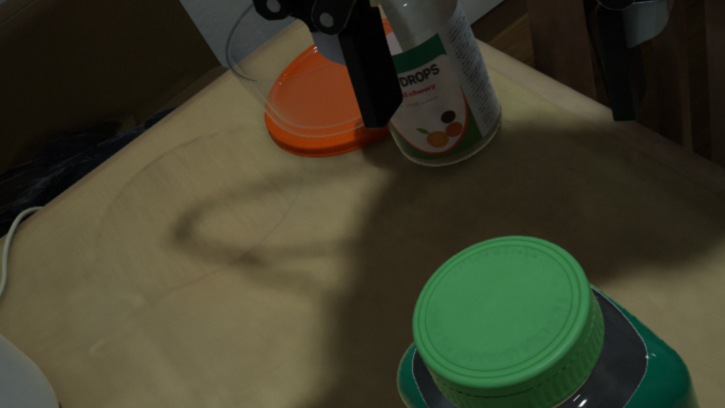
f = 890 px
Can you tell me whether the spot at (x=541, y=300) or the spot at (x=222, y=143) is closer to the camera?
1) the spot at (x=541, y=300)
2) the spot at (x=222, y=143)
1)
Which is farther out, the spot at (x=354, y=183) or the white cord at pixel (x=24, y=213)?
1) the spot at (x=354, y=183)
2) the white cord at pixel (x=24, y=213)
2)
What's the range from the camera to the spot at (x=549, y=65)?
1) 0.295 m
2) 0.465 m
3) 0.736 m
3)
